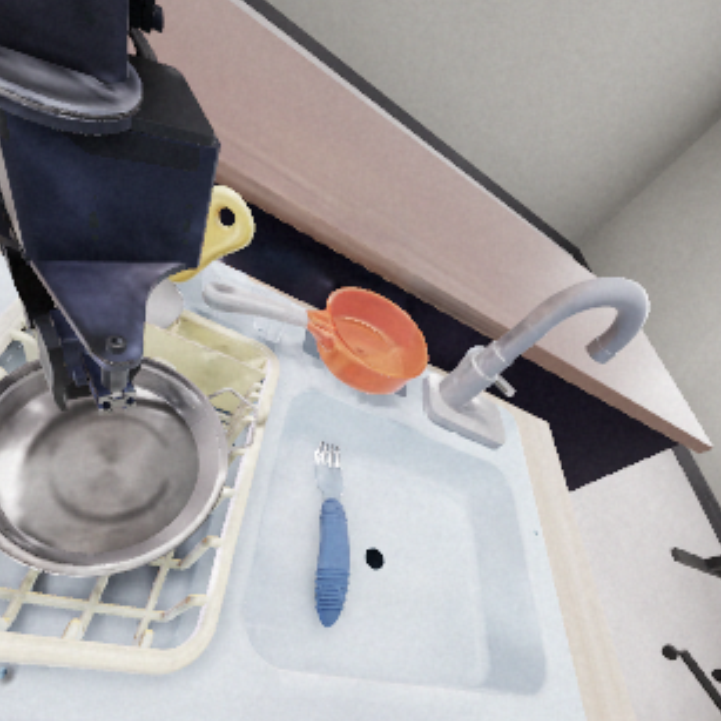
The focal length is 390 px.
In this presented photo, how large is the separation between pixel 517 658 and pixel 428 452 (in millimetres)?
161

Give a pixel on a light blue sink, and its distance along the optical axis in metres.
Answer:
[492, 649], 0.251 metres

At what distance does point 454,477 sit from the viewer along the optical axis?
0.33m

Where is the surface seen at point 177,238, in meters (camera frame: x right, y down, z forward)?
(-0.058, -0.035, 0.133)

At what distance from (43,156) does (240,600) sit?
168 mm

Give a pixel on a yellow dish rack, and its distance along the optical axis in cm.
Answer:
(186,351), 23.8 cm

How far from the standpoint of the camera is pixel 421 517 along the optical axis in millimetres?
312

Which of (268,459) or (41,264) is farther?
(268,459)

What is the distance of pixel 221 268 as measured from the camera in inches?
10.45

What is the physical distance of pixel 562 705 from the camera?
200 mm

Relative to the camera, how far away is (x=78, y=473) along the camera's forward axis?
17.4cm

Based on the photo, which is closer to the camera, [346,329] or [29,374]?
[29,374]

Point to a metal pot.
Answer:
[45, 517]

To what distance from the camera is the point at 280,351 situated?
0.910 feet

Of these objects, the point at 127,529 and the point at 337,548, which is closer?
the point at 127,529

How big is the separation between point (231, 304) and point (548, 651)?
299 mm

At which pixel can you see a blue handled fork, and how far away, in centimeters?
[329, 546], 23.6 centimeters

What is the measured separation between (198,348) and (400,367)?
16.2cm

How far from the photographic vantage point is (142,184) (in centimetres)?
11.5

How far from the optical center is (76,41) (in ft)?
0.30

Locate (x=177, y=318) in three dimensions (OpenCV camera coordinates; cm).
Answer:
(-10.8, -1.9, 23.9)
